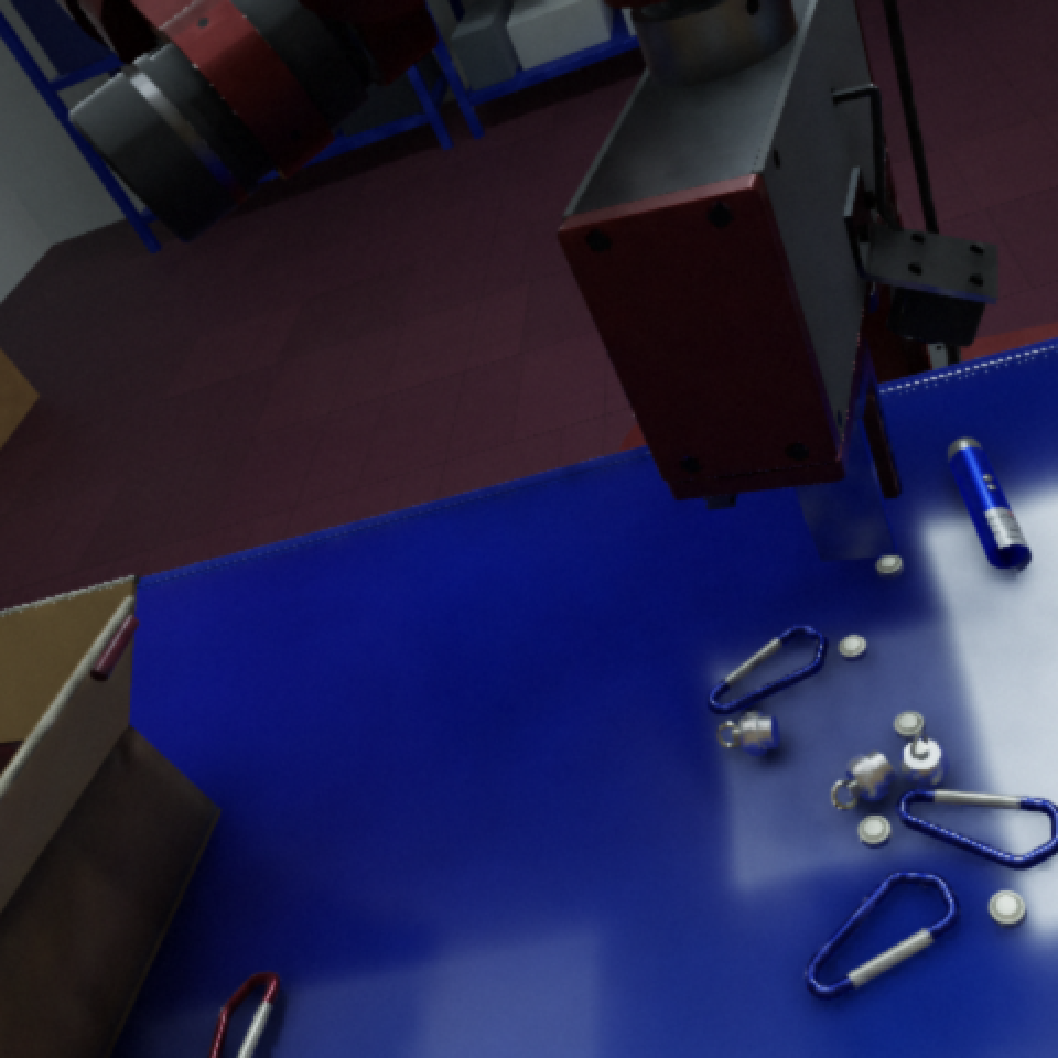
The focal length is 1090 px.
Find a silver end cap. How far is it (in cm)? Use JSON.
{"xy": [746, 735], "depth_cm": 32.8}
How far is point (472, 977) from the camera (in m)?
0.31
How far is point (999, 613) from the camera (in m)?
0.35
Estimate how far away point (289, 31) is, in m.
0.44
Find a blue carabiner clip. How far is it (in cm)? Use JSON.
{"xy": [812, 981], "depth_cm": 27.4}
